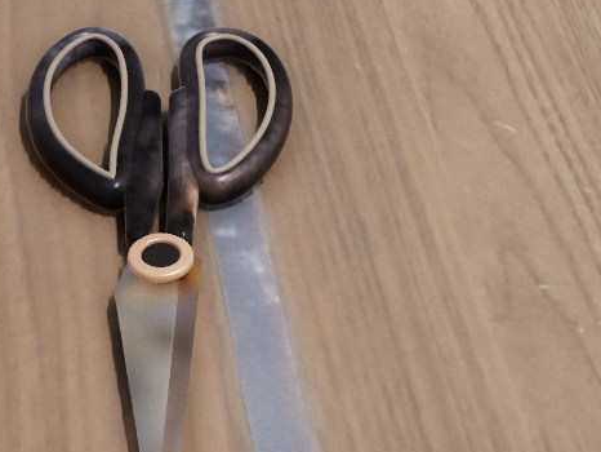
What's the as-the-crow-flies distance from pixel (350, 249) to pixel (1, 306)? Answer in a sentence. -> The real-world distance between pixel (350, 249) and pixel (1, 306) is approximately 11.7 centimetres.
What's the as-the-crow-flies distance from pixel (519, 217) to pixel (517, 437)? Answer in a sentence. -> The real-world distance between pixel (519, 217) and pixel (517, 437) is approximately 10.1 centimetres.
What's the as-the-crow-flies distance from pixel (56, 297) to pixel (305, 419)? Answer in a sentence. -> The real-world distance between pixel (56, 297) and pixel (305, 419) is approximately 9.5 centimetres.
